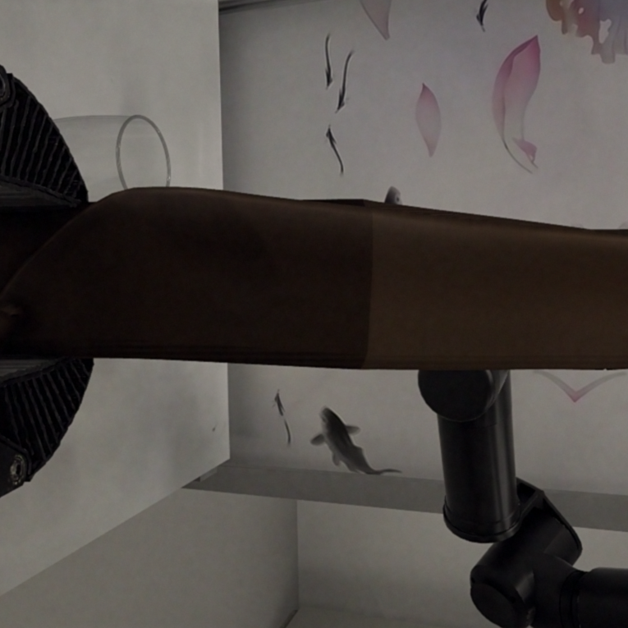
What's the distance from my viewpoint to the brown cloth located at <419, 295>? 0.158 m
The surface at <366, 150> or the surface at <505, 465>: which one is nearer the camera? the surface at <505, 465>
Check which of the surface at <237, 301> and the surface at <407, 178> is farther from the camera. the surface at <407, 178>
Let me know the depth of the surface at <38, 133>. 0.160 m
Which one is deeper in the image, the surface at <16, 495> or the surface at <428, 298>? the surface at <16, 495>
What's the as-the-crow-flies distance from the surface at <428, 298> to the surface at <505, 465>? 0.550 m
